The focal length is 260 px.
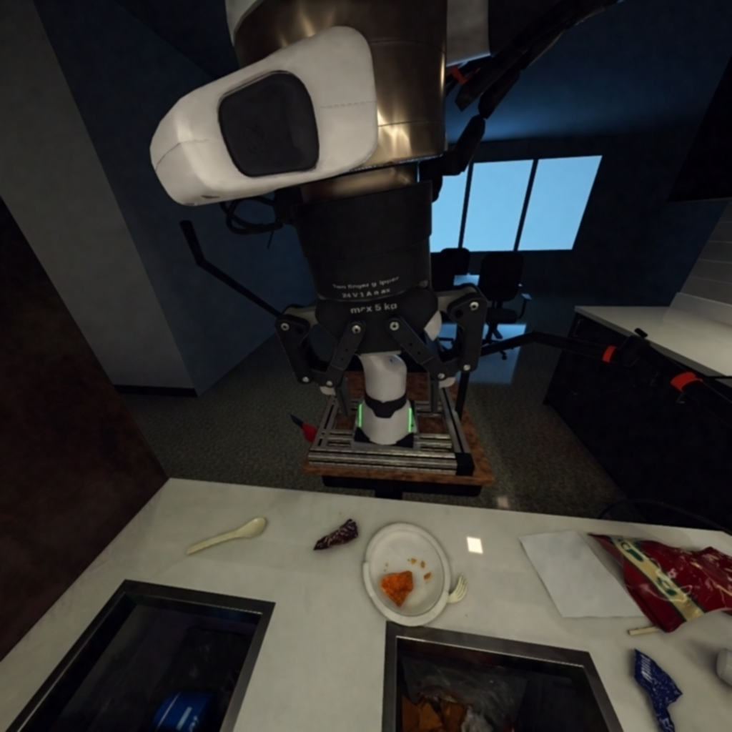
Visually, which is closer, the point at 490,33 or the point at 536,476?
the point at 490,33

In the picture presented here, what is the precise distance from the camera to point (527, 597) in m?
0.42

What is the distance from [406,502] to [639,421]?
156.7 centimetres

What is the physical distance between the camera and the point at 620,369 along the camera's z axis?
4.851 ft

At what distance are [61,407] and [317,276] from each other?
1.901 ft

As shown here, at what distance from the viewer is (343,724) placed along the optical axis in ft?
1.04

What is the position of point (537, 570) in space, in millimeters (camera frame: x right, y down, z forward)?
(303, 361, 449)

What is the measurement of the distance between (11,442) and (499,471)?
6.455 feet

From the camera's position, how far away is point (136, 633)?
0.56m

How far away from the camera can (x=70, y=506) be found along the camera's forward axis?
0.45m

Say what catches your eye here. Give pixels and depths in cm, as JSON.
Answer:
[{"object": "blue candy wrapper", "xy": [670, 693], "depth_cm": 32.3}, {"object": "beige spoon", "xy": [247, 528], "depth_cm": 52.5}, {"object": "white plate", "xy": [421, 558], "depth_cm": 47.1}, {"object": "white napkin", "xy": [580, 576], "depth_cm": 44.0}, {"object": "red bag", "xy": [660, 595], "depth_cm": 39.9}]

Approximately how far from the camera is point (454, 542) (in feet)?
1.62

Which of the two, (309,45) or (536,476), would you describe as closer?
(309,45)

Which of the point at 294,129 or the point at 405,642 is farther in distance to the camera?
the point at 405,642

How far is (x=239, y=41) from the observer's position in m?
0.09

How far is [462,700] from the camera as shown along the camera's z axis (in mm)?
515

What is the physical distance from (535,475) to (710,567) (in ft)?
4.44

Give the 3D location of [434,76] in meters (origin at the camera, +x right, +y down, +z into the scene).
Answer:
(0.026, -0.109, 0.097)
